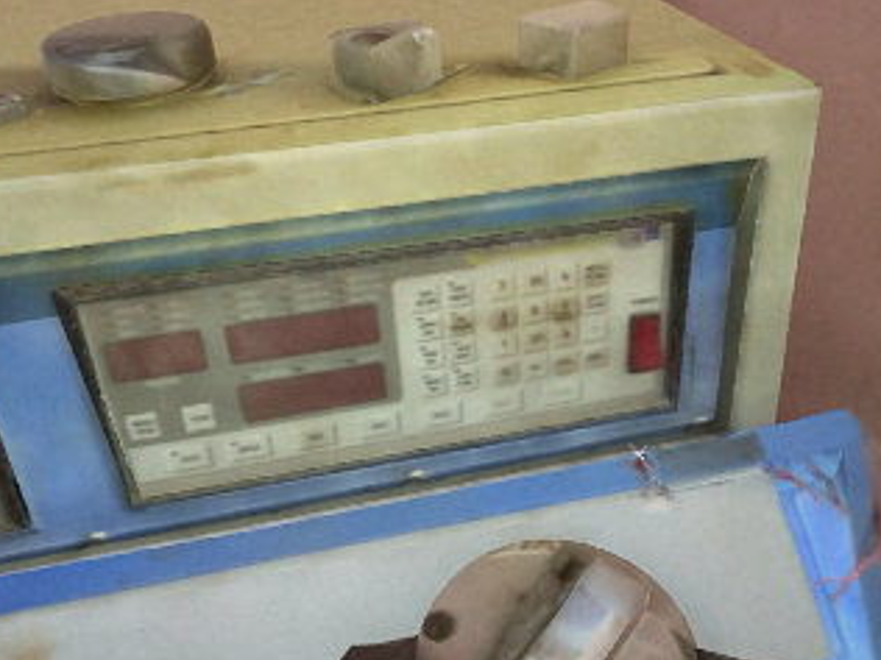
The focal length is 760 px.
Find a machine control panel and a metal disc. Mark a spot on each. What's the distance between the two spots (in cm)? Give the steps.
Machine control panel: pixel (355, 366), depth ≈ 32.8 cm
Metal disc: pixel (157, 57), depth ≈ 31.4 cm
Difference in the image plane ≈ 15.1 cm
Depth difference = 32.8 − 31.4 = 1.4 cm
Distance = √(difference in the image plane² + depth difference²) = √(15.1² + 1.4²) = 15.2 cm
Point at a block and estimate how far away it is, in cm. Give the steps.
Position in the image: (561, 40)
Opposite edges: (518, 40), (629, 40)
Span in pixels = 629 − 518 = 111 px
True span ≈ 4.9 cm
Depth = focal length × true span ÷ span in pixels = 760 × 4.9 ÷ 111 = 33.5 cm
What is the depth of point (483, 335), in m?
0.335
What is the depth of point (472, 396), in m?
0.345
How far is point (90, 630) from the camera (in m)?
0.261
